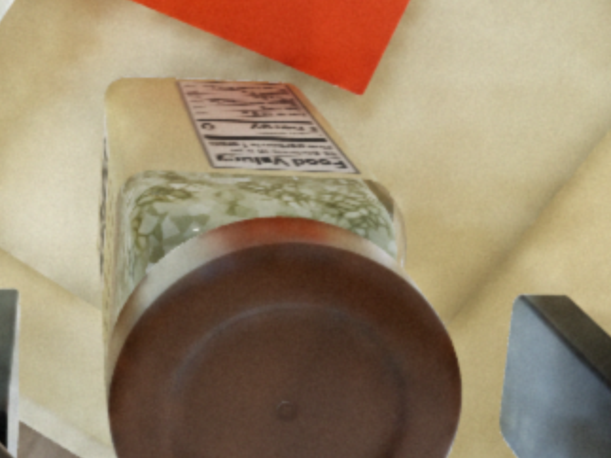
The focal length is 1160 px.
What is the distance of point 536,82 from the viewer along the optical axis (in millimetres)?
256

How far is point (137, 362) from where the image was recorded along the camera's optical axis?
145 millimetres

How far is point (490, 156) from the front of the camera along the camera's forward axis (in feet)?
0.853

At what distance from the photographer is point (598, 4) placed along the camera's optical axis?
25.3 cm

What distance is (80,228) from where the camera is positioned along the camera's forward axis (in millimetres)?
248

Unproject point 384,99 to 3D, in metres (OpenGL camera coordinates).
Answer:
(0.016, 0.027, -0.251)

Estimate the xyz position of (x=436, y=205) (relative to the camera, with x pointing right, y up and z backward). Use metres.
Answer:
(0.027, 0.005, -0.261)

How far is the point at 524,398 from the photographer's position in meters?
0.166

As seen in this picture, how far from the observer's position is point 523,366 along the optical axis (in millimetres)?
166

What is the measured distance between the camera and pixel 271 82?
0.780ft

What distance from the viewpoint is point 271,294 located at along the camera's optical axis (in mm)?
146
